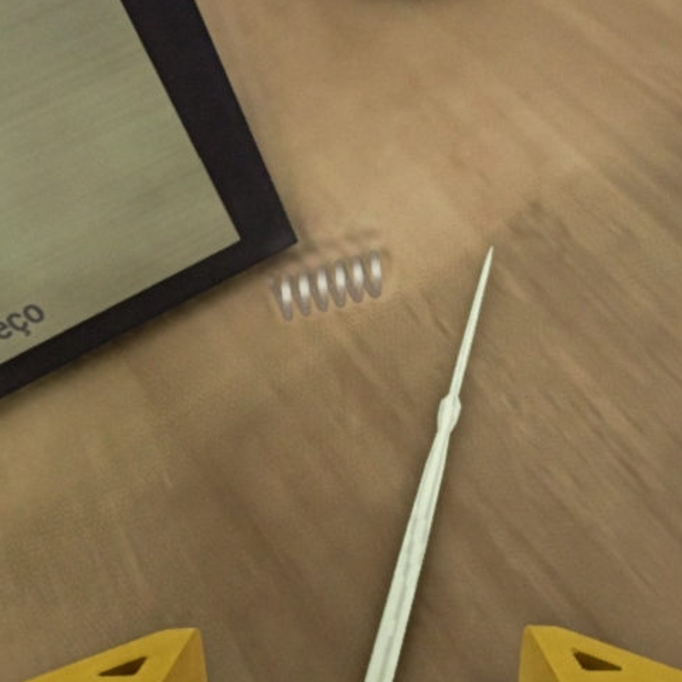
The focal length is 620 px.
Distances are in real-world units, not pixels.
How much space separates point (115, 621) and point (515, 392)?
5.00 inches

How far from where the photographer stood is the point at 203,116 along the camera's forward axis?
0.171m

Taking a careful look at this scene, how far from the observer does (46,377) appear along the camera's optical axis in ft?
0.647

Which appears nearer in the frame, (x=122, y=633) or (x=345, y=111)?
(x=122, y=633)

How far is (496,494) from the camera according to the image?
0.170m

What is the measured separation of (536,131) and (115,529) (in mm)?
190

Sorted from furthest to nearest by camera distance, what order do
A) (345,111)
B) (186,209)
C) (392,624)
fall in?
(345,111), (186,209), (392,624)

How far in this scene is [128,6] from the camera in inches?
5.93

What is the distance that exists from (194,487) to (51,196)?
0.087 metres

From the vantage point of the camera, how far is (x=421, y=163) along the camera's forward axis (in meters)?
0.218

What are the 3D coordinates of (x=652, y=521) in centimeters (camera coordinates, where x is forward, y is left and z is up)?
(16.3, -8.4, -4.9)

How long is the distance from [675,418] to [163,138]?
16.3 cm

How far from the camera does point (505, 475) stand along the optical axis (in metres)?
0.172

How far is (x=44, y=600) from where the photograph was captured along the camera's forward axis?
6.70 inches

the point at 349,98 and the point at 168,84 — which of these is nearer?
the point at 168,84

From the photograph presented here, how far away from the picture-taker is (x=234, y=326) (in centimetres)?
19.8

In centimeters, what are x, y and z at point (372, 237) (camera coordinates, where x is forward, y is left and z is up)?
(20.7, -1.1, 3.5)
